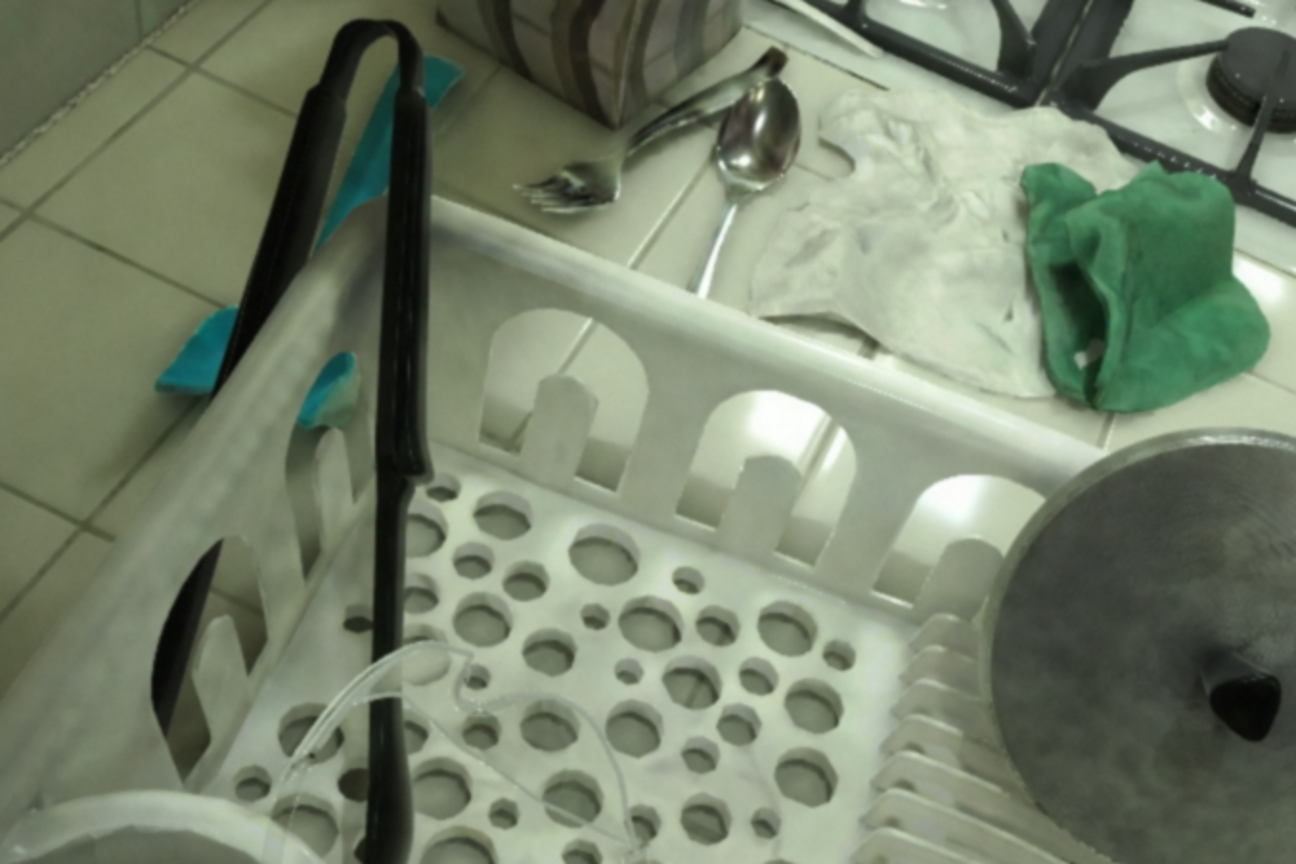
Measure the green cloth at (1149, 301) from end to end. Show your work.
True size ≈ 11.5 cm
Endpoints: (1131, 178), (1165, 407)
Size in the image = sqrt((1165 - 1131)^2 + (407 - 178)^2) = 232 px
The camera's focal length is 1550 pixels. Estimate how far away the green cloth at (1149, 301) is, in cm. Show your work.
Distance from the camera = focal length * true size / size in the image = 1550 * 11.5 / 232 = 76.8 cm
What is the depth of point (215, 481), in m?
0.45
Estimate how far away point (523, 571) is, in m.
0.58
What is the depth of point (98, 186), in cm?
64.9
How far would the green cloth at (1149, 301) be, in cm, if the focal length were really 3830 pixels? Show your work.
Distance from the camera = focal length * true size / size in the image = 3830 * 11.5 / 232 = 189.8 cm
